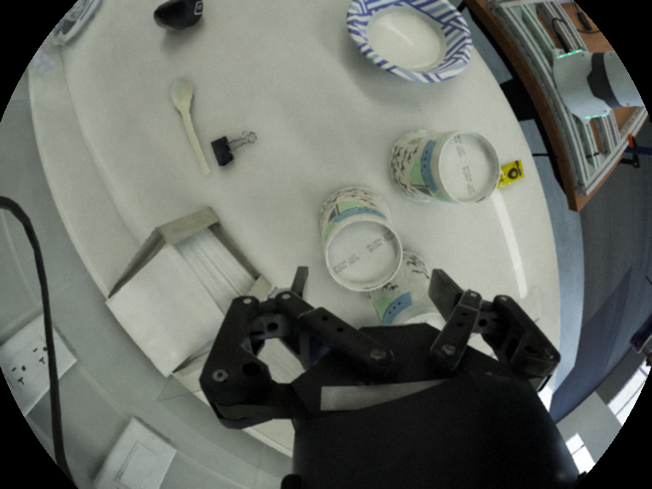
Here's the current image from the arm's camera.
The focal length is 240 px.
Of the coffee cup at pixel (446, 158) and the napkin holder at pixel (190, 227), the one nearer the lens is the coffee cup.
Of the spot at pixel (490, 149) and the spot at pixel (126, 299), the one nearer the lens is the spot at pixel (490, 149).
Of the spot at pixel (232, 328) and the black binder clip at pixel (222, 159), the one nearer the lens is the spot at pixel (232, 328).
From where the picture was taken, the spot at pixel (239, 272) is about 294 mm away.
